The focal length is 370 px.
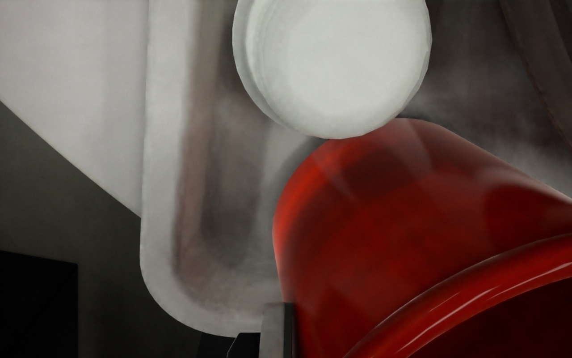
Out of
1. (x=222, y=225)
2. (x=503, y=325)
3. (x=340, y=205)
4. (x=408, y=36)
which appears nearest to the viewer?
(x=408, y=36)

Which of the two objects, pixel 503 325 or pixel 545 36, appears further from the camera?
pixel 503 325

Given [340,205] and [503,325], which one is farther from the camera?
[503,325]

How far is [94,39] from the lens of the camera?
126 mm

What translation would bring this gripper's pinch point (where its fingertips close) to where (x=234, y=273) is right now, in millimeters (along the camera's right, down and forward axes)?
(-24, 1, 59)

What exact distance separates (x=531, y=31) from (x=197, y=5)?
75 mm

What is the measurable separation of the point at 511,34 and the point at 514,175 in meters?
0.029

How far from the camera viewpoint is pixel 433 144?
0.096 m

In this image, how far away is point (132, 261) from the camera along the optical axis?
106.0cm

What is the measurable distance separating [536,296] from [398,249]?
0.079 meters

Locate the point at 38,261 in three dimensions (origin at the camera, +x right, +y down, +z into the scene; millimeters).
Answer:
(-682, 227, 1029)

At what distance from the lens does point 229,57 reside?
0.123 meters

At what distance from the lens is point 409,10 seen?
53 mm

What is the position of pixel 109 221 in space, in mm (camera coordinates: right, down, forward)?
(-474, 114, 1004)

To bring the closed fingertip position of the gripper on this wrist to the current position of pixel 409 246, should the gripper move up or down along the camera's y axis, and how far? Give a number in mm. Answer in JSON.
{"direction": "up", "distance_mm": 25}

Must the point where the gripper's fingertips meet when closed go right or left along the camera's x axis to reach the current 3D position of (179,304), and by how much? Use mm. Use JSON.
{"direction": "left", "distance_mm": 41}

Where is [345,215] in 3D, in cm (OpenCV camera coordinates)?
(1.3, 0.8, 8.5)

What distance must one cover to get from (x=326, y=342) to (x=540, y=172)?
0.120 metres

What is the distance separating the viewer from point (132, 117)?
0.452ft

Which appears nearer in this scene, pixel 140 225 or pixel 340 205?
pixel 340 205

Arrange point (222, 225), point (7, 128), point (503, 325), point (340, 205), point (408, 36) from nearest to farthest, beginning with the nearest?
point (408, 36) → point (340, 205) → point (503, 325) → point (222, 225) → point (7, 128)

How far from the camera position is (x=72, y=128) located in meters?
0.140

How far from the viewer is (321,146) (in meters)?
0.119

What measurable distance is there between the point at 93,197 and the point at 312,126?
104.6 cm

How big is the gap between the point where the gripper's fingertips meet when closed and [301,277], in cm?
1.5

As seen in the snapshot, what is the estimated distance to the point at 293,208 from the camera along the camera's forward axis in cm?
10.9
